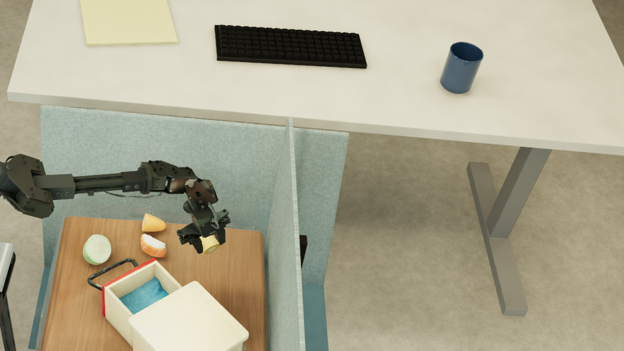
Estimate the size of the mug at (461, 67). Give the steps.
Real size ≈ 12.2 cm
Edges: (452, 93), (470, 43)
Size in pixels = √((470 - 452)² + (93 - 43)²) = 53 px
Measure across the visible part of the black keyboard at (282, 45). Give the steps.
Real size ≈ 35.6 cm
Edges: (215, 42), (362, 50)
Size in pixels = √((362 - 215)² + (50 - 42)²) = 147 px
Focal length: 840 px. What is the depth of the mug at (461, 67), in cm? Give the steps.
Depth = focal length × real size / size in pixels = 840 × 12.2 / 53 = 193.4 cm
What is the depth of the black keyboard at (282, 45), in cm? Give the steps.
Depth = focal length × real size / size in pixels = 840 × 35.6 / 147 = 203.4 cm
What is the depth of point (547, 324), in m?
2.54
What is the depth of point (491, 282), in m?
2.62
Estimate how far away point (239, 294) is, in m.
1.60
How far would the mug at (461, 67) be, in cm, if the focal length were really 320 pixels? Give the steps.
Depth = focal length × real size / size in pixels = 320 × 12.2 / 53 = 73.7 cm
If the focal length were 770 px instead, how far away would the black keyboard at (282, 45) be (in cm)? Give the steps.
Depth = focal length × real size / size in pixels = 770 × 35.6 / 147 = 186.5 cm
